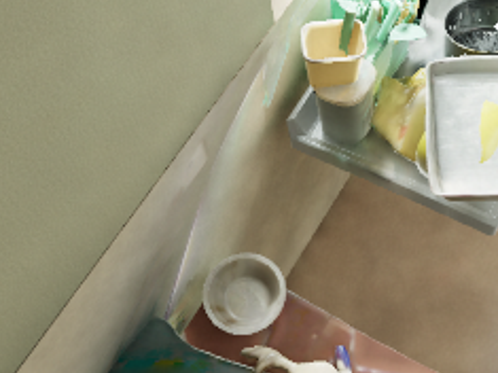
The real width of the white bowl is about 0.20m.
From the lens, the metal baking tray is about 1.46m away.
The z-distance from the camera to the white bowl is 1.65m.
